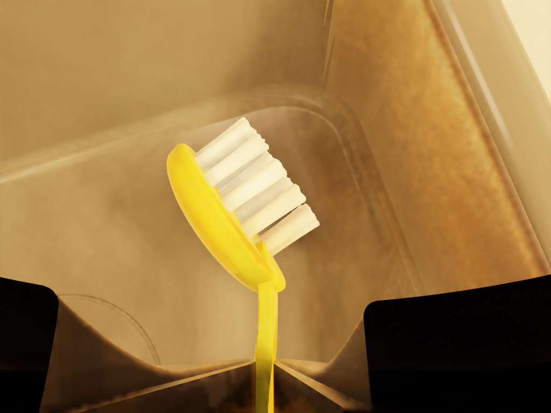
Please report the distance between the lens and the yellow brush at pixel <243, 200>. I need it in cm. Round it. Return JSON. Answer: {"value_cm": 9}
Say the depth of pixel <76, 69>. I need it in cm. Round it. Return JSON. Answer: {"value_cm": 11}
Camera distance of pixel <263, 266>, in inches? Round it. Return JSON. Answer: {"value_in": 4}
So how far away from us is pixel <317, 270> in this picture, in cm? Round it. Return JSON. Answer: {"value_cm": 14}
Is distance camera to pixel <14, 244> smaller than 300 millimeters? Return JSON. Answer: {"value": true}
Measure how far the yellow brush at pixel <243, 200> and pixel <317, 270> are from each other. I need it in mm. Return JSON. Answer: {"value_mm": 52}
